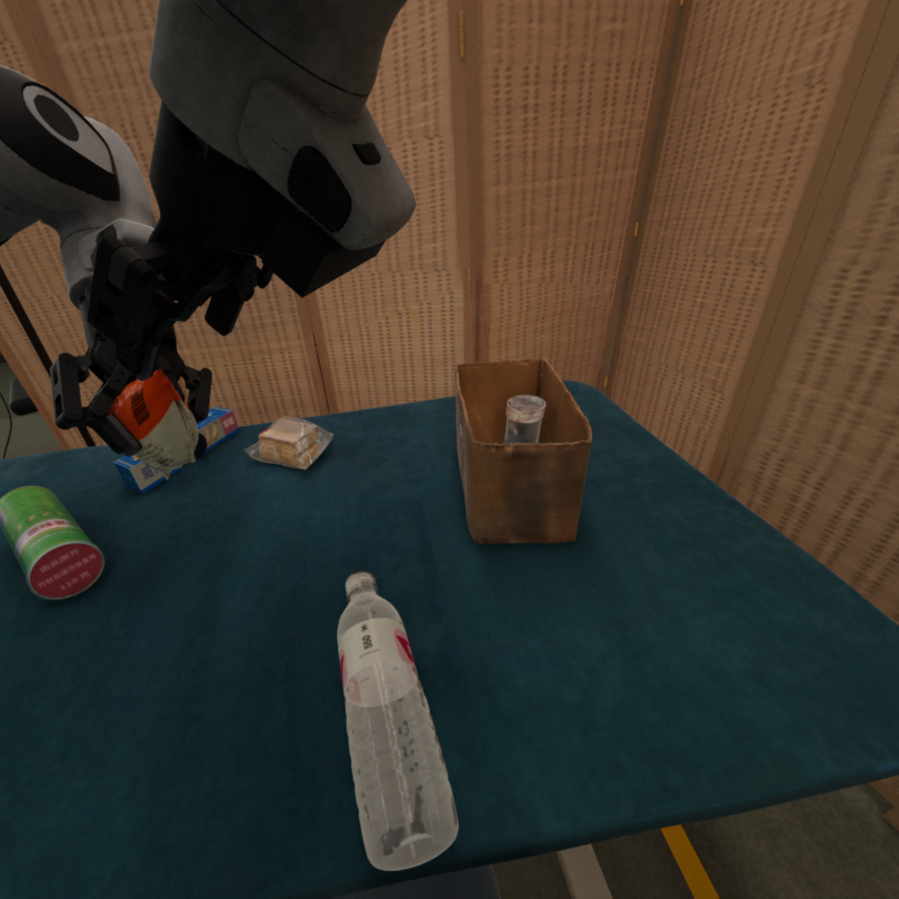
1. What's the minimum gripper opening that fits around the clear water bottle at x=403, y=806?
63 millimeters
2. What's the depth to the green chips can at x=36, y=506?
554 millimeters
3. For this photo, is the bread at x=280, y=437 or the brown cardboard box at x=550, y=474 closer to the camera?
the brown cardboard box
